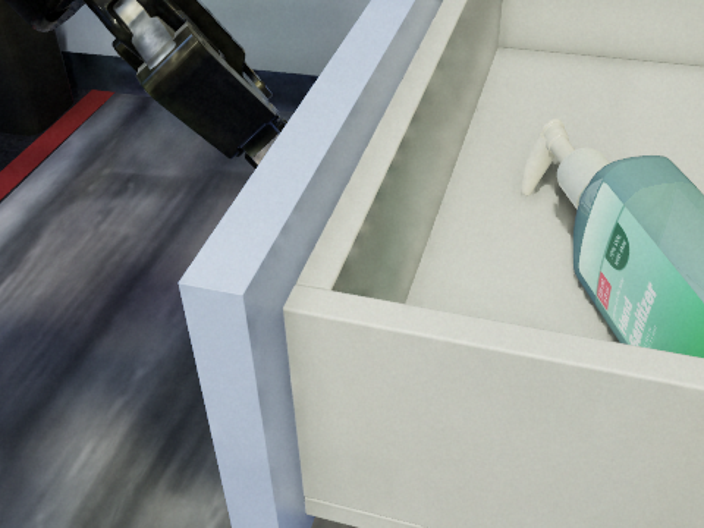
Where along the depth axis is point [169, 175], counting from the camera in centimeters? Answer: 169.1 cm
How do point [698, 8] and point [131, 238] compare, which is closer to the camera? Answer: Point [698, 8]
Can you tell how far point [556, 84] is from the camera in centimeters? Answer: 55.7 cm
